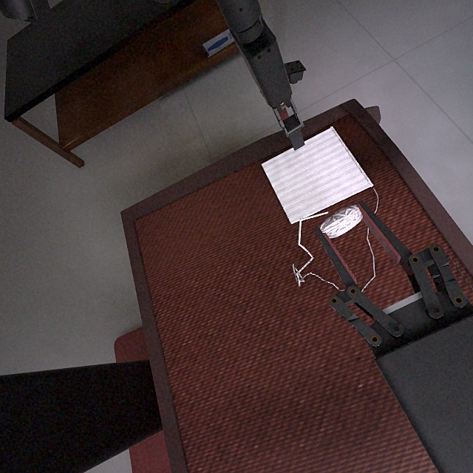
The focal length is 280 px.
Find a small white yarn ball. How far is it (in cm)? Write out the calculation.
Location: (342, 225)
Endpoints: (326, 232), (359, 209)
Size in the image = √((359 - 326)² + (232 - 209)²) = 40 px
Physical size ≈ 4.2 cm
Distance from the camera = focal length · physical size / size in the image = 280 · 4.2 / 40 = 29.4 cm
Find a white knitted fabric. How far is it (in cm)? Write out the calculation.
Location: (324, 171)
Endpoints: (276, 194), (353, 156)
Size in the image = √((353 - 276)² + (194 - 156)²) = 86 px
Physical size ≈ 17.2 cm
Distance from the camera = focal length · physical size / size in the image = 280 · 17.2 / 86 = 56.0 cm
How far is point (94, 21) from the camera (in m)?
1.167
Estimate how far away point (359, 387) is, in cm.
45.5
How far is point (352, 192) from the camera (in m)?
0.555
